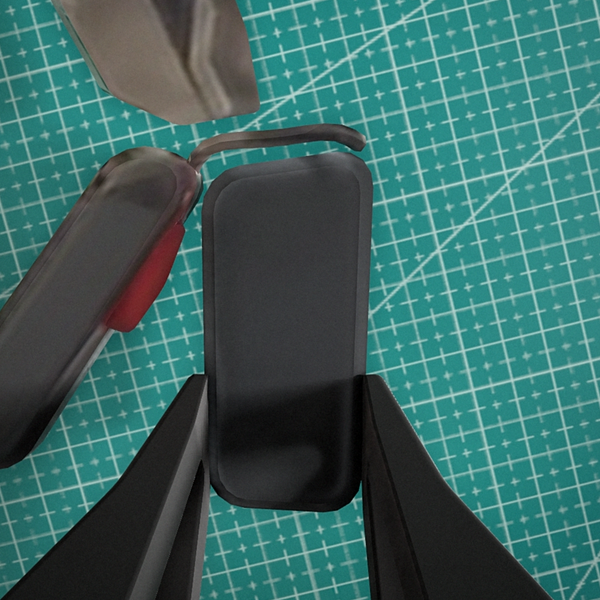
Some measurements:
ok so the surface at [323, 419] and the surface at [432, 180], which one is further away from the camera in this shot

the surface at [432, 180]

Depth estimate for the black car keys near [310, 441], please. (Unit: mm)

128 mm

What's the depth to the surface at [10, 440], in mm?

131 mm

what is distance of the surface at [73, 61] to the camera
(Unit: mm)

169 mm

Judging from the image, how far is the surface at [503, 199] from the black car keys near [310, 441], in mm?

81 mm

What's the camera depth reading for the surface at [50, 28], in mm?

168 mm

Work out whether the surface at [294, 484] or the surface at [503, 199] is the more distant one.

the surface at [503, 199]

